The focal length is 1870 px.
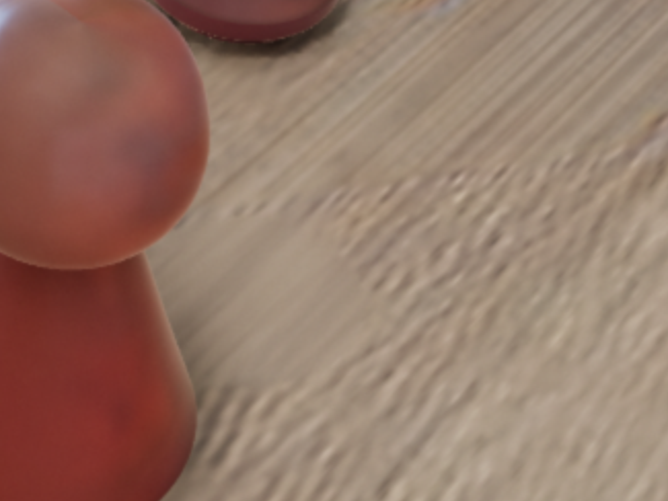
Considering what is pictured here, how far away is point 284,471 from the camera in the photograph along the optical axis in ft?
0.816

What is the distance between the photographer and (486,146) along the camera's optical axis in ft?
0.960

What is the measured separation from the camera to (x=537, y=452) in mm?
257

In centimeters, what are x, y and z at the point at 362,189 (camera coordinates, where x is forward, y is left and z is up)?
(28.3, -0.4, 0.9)

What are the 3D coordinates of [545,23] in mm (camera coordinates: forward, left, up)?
(313, -35, 38)

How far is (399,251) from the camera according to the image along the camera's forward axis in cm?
27.6

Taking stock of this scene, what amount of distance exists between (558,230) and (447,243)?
0.058 ft

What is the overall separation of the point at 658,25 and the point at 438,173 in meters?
0.055

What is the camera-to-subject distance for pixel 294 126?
0.947ft

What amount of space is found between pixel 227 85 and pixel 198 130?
0.092m

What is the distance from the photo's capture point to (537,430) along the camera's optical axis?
260mm

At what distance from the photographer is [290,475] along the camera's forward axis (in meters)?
0.249

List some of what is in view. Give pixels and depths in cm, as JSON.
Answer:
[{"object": "red pawn", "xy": [62, 306], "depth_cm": 21.5}]

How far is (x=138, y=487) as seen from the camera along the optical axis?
9.34 inches
